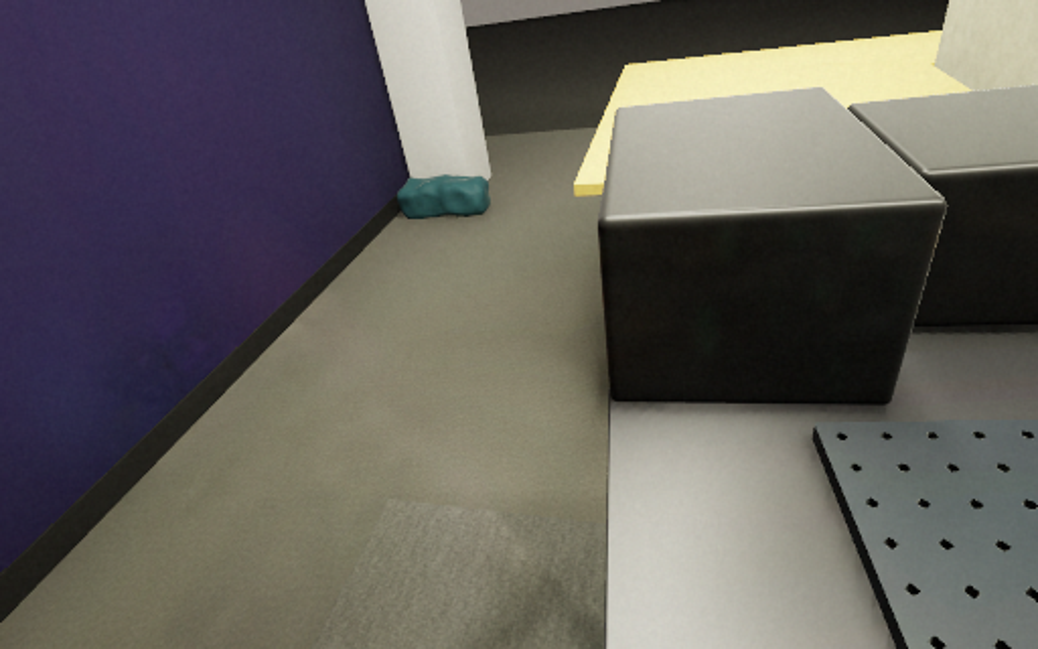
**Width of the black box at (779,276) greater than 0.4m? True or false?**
False.

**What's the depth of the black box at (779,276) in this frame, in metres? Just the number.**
0.35

